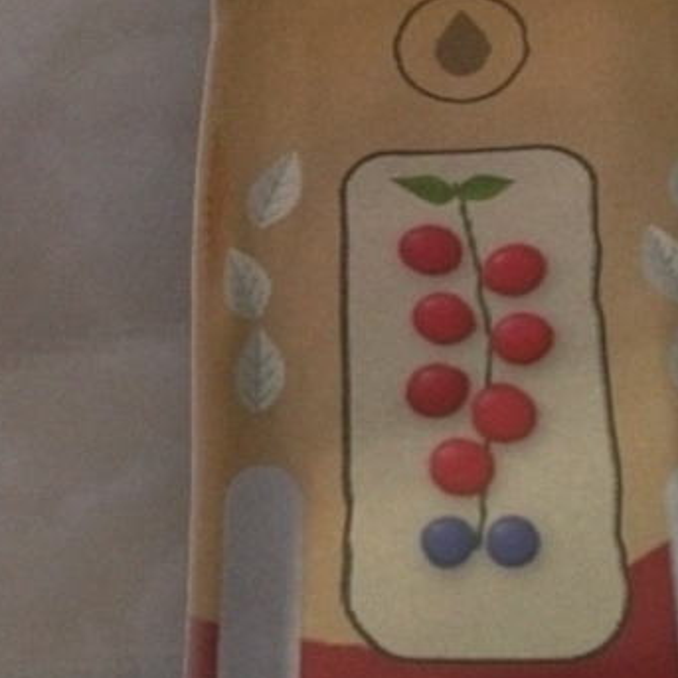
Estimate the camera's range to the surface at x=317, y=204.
approx. 7.3 inches
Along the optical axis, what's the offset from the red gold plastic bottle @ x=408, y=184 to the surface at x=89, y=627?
approx. 1.8 inches
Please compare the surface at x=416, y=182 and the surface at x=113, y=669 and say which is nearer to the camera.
the surface at x=416, y=182
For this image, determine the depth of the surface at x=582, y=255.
approx. 7.2 inches
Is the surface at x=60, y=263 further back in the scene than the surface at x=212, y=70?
yes
